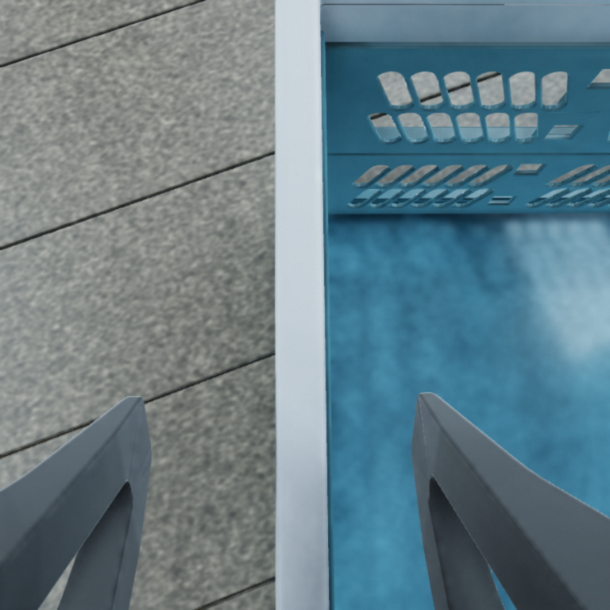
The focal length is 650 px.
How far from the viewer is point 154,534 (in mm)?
263

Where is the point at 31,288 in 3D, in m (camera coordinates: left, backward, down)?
(0.118, -0.281, -0.007)

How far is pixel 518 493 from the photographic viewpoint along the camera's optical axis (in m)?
0.075

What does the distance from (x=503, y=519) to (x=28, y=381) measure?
0.801 feet

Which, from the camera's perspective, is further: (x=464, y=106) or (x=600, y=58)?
(x=464, y=106)

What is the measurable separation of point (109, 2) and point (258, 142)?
10.0cm

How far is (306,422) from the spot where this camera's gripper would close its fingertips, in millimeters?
9

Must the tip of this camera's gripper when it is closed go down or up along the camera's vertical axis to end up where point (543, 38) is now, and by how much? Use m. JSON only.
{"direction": "up", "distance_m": 0.086}

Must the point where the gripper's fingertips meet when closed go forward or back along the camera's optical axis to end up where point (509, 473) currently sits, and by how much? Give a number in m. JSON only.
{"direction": "back", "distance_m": 0.036}

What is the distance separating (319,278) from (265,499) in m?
0.161

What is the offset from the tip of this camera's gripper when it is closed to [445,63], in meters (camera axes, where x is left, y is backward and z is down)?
(-0.040, -0.051, -0.083)

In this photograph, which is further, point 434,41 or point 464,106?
point 464,106

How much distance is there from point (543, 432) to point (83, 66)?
26.0 centimetres

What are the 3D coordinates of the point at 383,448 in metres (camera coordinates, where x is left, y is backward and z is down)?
(-0.032, -0.266, 0.059)

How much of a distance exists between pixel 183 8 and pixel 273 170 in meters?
0.092

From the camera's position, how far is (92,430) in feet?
0.313

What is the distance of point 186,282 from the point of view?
28.2cm

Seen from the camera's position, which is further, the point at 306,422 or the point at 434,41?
the point at 434,41

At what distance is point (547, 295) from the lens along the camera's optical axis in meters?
0.279

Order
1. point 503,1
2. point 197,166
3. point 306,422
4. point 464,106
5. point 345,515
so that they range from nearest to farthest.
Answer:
point 306,422 → point 503,1 → point 464,106 → point 345,515 → point 197,166

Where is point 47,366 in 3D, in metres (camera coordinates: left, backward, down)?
(0.109, -0.275, 0.026)

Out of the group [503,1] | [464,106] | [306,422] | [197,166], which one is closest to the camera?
[306,422]

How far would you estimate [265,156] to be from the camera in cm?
29.7

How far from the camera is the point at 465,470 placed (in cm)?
8.5

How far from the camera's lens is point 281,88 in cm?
13.8

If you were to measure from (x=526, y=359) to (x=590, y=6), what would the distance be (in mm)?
158

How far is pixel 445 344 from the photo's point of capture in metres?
0.275
